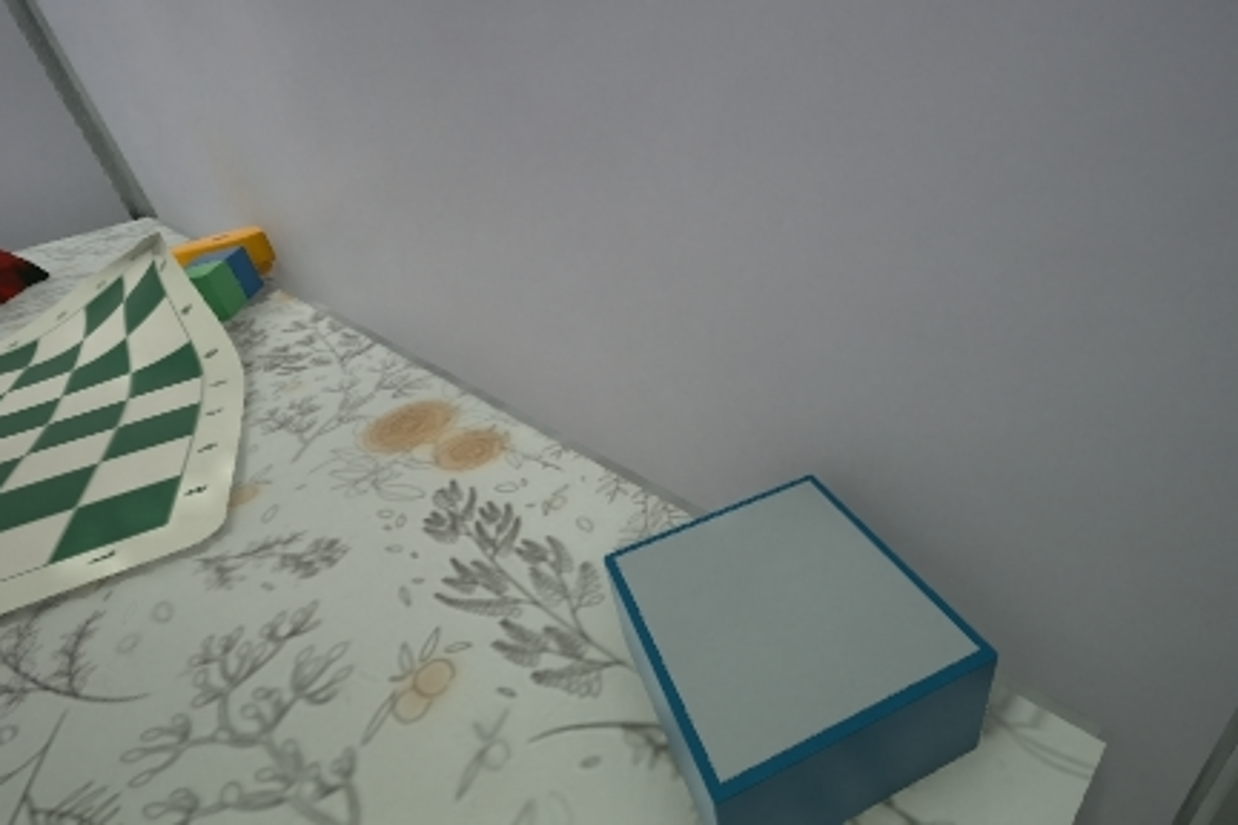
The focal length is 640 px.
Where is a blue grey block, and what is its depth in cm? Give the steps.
Position in the image: (821, 634)
Endpoints: (656, 717), (939, 598)
Span in the image = sqrt((939 - 656)^2 + (717 - 598)^2) = 307 px
Actual span: about 6.1 cm
Depth = focal length * actual span / span in the image = 640 * 6.1 / 307 = 12.7 cm
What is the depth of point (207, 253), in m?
0.47
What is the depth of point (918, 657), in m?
0.12
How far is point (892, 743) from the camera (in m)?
0.11
